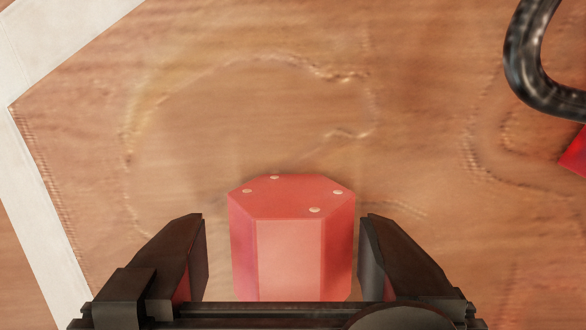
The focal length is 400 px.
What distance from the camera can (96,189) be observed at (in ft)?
0.501

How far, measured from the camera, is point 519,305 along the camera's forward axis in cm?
16.8

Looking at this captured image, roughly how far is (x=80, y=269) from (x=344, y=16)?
144 millimetres

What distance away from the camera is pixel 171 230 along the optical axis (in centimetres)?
12.4

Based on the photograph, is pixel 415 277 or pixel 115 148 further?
pixel 115 148

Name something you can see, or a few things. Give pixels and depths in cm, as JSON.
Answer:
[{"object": "red hexagonal block", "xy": [278, 212], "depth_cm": 11.9}, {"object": "drawer", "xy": [528, 58], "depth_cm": 8.8}]

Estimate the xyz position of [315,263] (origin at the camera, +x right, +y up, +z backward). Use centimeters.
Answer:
(0.7, -3.0, -12.0)

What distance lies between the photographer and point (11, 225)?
0.159 metres

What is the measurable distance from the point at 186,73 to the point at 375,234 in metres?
0.083

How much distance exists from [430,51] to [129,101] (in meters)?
0.106

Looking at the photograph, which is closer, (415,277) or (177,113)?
(415,277)

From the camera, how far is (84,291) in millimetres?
168

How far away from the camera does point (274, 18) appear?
0.131m

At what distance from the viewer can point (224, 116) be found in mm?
142

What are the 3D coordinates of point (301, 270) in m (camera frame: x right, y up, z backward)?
(0.003, -0.032, -0.121)

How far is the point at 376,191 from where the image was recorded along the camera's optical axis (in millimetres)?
151

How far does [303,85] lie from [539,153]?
90 mm

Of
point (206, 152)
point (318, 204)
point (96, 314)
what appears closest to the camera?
point (96, 314)
